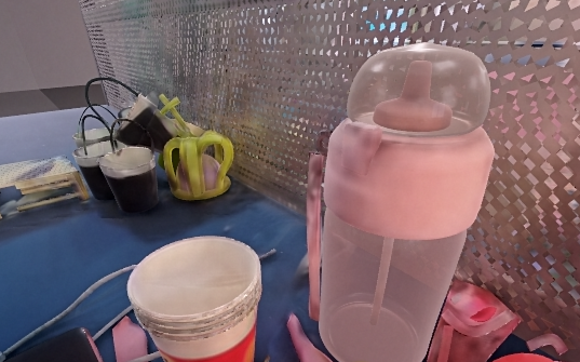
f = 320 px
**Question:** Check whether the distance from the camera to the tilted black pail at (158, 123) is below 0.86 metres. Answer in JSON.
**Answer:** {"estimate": true}

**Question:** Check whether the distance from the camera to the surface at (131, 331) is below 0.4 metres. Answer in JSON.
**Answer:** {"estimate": true}

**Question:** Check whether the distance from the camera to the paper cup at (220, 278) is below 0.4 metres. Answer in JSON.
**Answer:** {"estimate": true}

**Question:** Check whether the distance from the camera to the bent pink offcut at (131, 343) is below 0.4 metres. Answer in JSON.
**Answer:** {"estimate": true}

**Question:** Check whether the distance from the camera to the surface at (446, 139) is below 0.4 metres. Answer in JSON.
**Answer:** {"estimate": true}

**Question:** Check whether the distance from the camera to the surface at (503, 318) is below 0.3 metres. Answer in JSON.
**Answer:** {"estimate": true}

